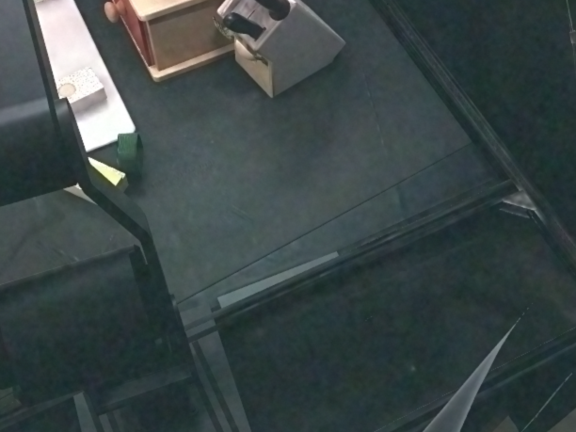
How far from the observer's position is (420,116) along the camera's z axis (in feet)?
2.92

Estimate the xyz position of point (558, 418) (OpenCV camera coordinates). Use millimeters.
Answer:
(367, 274, 1071)

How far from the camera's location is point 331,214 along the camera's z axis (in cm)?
83.1

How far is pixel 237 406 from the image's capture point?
71.6cm

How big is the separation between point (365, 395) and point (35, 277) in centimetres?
44.9

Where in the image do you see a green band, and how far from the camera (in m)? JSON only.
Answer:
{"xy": [128, 143], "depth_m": 0.824}

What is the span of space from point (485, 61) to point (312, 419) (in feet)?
1.34

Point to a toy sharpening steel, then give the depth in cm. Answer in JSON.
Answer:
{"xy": [272, 4], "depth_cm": 77.0}

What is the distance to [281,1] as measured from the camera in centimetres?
79.1

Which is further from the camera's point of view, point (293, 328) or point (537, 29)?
point (293, 328)

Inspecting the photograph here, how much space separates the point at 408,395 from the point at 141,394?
25.6 centimetres

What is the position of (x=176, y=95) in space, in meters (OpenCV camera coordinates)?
(-0.127, -0.138, 0.904)

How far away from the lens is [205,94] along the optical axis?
905mm

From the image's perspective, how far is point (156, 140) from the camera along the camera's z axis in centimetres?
87.5

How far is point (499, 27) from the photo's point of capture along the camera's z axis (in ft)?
2.56

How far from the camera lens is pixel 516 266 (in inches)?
31.64

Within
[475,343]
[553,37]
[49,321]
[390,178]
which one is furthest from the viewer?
[390,178]

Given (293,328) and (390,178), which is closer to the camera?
(293,328)

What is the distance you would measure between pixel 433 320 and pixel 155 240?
0.958 feet
